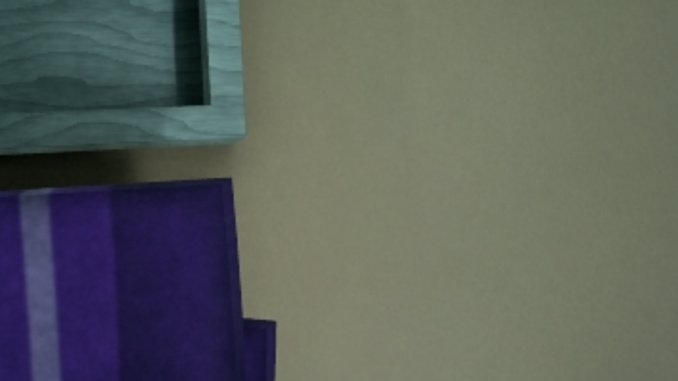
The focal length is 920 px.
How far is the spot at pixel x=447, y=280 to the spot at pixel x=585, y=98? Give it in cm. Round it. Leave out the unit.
7
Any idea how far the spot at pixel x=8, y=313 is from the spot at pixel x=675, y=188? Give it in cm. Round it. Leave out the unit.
20
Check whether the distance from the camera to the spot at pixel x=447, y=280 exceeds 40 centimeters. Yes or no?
No.
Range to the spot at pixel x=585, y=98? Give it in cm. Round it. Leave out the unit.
28
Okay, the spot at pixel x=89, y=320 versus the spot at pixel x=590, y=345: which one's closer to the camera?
spot at pixel x=89, y=320
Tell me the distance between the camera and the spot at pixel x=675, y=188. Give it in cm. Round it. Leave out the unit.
28
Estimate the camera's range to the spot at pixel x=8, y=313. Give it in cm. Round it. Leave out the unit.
18
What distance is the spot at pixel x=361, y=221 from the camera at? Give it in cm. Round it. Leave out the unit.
26
